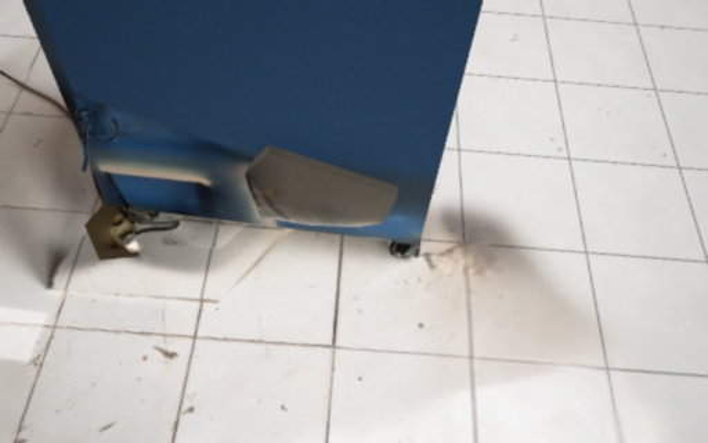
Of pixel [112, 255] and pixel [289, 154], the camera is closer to pixel [289, 154].
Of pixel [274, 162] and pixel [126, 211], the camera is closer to pixel [274, 162].
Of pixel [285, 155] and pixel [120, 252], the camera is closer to pixel [285, 155].
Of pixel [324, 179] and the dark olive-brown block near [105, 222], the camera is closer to pixel [324, 179].
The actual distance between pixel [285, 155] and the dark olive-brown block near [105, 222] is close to 0.54 m.
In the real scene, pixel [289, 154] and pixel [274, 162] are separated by 0.03 m, point to point.
